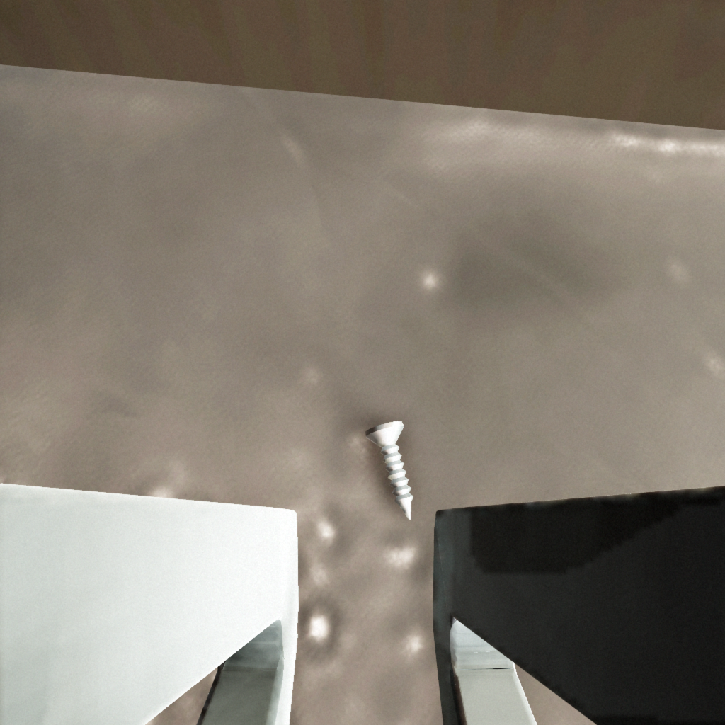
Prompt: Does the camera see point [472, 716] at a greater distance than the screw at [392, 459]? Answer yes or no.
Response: no

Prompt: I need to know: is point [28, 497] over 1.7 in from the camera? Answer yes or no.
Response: no

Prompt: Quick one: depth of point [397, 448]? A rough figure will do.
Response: 12 cm

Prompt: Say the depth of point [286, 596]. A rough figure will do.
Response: 7 cm

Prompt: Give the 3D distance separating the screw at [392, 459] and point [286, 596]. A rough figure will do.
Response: 5 cm

